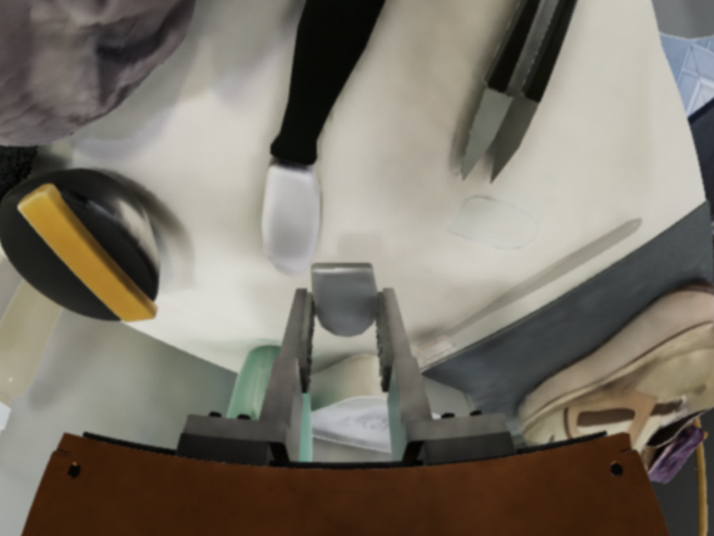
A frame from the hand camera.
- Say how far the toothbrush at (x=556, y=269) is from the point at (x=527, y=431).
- Approximately 24cm
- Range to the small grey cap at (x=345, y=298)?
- Approximately 14cm
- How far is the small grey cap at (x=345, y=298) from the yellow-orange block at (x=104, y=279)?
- Approximately 11cm
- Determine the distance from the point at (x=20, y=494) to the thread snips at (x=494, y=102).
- Approximately 34cm
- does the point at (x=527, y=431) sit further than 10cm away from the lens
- Yes
